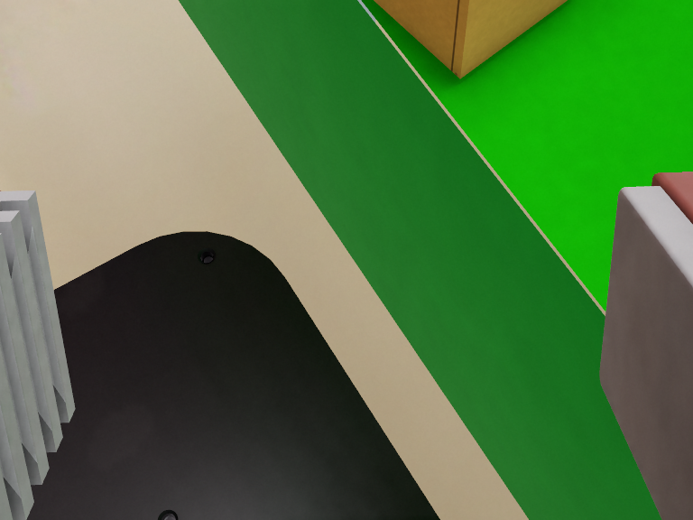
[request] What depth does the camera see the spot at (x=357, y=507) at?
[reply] approx. 58.5 centimeters
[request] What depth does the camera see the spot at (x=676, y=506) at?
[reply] approx. 6.1 centimeters
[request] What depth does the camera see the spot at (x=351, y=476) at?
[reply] approx. 59.4 centimeters
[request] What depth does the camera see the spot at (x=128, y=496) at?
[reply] approx. 59.4 centimeters
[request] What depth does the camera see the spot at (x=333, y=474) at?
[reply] approx. 59.5 centimeters
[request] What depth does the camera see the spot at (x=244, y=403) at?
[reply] approx. 61.7 centimeters
